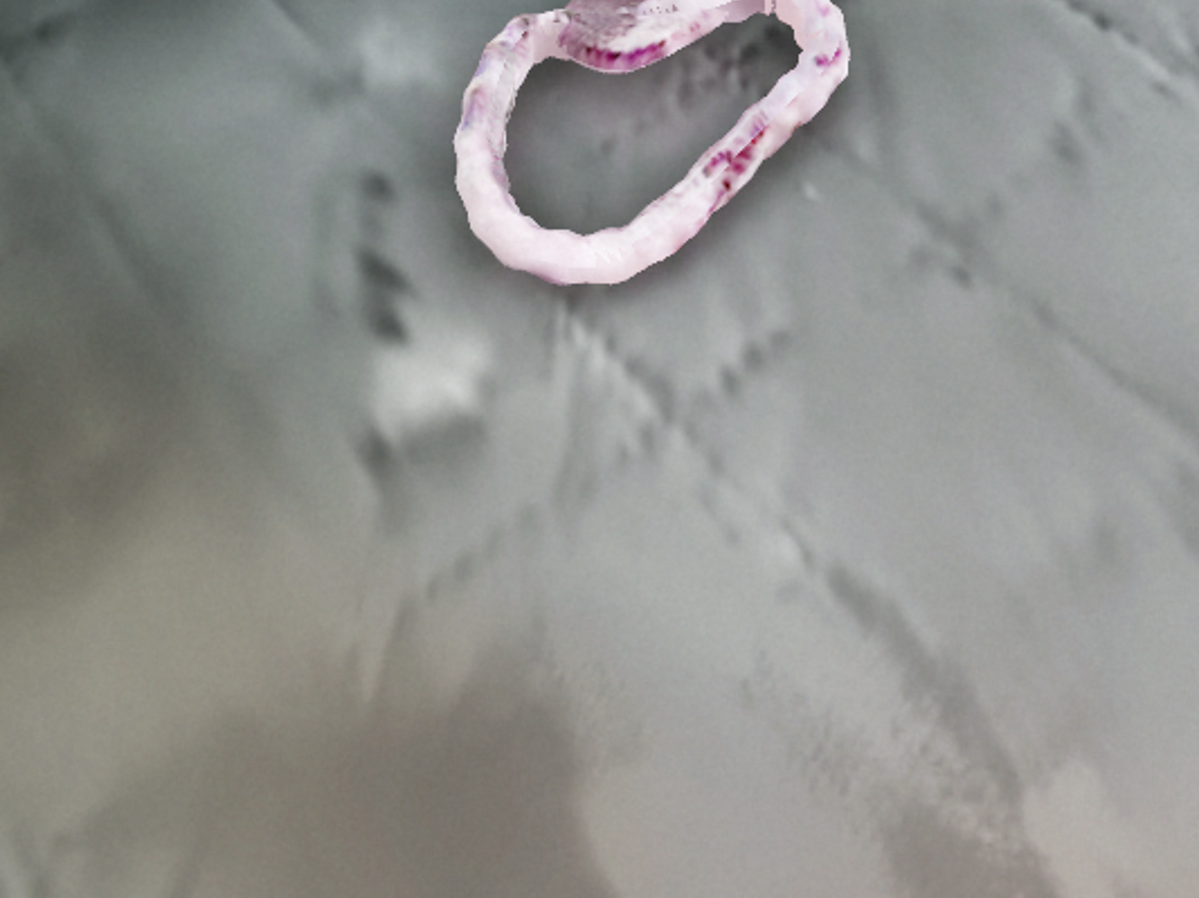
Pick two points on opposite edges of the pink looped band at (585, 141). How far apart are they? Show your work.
Real span ≈ 5.3 cm
Opposite edges: (454, 141), (785, 141)
Apparent span = 785 - 454 = 331 px
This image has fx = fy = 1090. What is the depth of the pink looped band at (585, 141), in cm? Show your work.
Distance = focal length * real span / apparent span = 1090 * 5.3 / 331 = 17.5 cm
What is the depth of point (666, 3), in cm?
18.3
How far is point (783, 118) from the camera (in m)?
0.176
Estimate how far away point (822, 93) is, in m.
0.177
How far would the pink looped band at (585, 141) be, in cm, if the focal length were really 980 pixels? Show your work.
Distance = focal length * real span / apparent span = 980 * 5.3 / 331 = 15.7 cm
